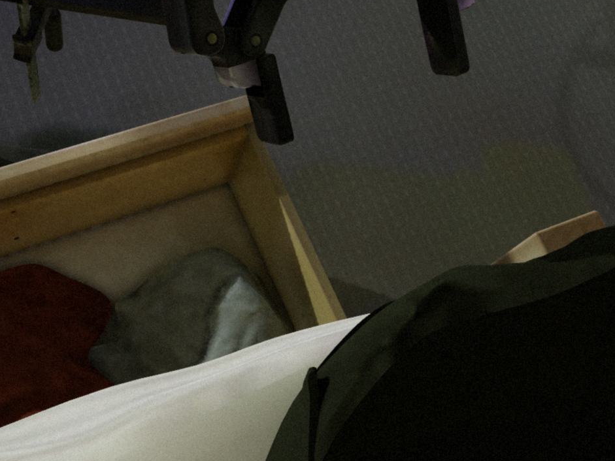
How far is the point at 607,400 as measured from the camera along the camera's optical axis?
0.33m

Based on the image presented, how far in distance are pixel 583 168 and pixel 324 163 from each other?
1.968ft

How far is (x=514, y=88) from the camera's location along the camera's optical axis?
2.03m

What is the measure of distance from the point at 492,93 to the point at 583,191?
29.4 cm

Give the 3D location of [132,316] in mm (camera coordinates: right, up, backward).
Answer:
(-196, -97, -994)

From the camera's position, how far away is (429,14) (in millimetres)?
407

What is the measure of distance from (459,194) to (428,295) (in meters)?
1.58

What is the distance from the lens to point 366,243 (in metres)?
1.80

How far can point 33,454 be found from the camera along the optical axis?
431mm

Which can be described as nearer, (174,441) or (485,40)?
(174,441)

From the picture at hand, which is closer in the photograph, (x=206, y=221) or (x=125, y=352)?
(x=125, y=352)

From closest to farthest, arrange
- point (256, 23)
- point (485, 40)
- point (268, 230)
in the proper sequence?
point (256, 23)
point (268, 230)
point (485, 40)

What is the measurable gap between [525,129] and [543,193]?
0.507 ft

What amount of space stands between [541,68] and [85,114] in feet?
3.41

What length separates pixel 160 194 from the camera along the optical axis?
107.7 cm

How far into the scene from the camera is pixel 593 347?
0.33 meters

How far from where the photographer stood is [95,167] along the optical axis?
95.4 cm

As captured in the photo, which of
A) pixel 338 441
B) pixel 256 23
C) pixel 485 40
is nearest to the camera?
pixel 338 441

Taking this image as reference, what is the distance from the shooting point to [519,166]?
1959 millimetres

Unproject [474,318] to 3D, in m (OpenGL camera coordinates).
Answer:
(0.059, -0.031, -0.317)

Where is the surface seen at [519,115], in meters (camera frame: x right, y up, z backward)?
(0.474, 0.256, -2.009)

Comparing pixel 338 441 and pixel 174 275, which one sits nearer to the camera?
pixel 338 441

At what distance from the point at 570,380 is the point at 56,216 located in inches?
30.32
